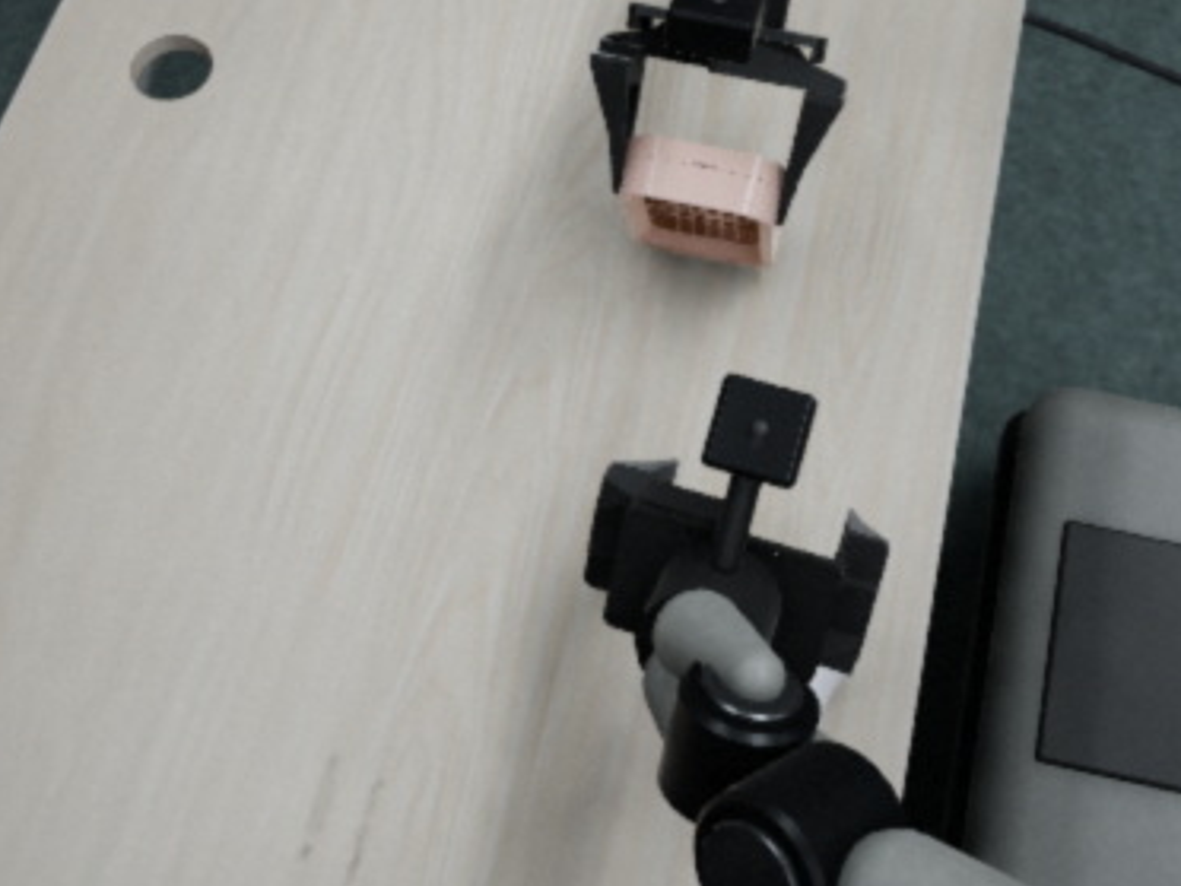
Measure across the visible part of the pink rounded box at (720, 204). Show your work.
True span ≈ 8.2 cm
Endpoints: (622, 186), (777, 215)
Span in the image = √((777 − 622)² + (215 − 186)²) = 158 px
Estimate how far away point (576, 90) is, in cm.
104.8
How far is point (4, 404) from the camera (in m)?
0.928
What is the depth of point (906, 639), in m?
0.895
